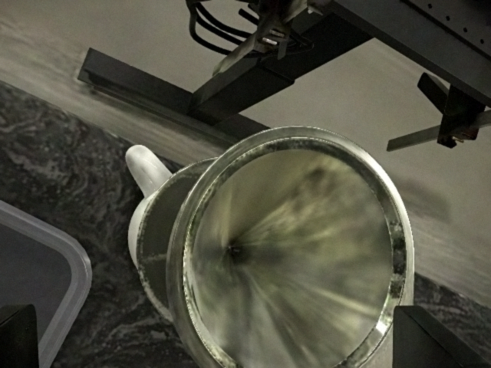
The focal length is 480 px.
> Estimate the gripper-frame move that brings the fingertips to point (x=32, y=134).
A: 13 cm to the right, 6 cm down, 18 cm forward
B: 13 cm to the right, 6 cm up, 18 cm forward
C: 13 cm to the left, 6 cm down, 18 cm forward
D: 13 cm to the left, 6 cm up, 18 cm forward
D
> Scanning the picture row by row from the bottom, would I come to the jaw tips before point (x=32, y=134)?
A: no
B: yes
B
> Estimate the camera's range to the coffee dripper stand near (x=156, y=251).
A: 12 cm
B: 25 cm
B
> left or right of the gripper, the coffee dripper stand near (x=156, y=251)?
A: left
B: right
A
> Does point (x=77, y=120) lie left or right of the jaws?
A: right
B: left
B
